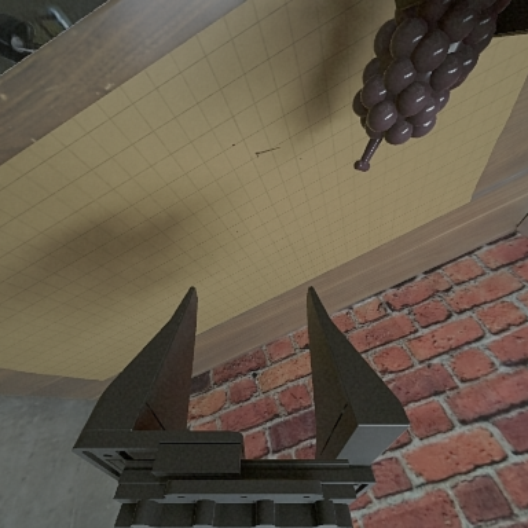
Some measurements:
[INFO] the spot at pixel x=318, y=79 forward separation from the fingertips along the tool axis: 19 cm.
[INFO] the spot at pixel x=308, y=3 distance from fingertips: 24 cm.
[INFO] lateral move to align with the spot at pixel x=318, y=79: 6 cm right.
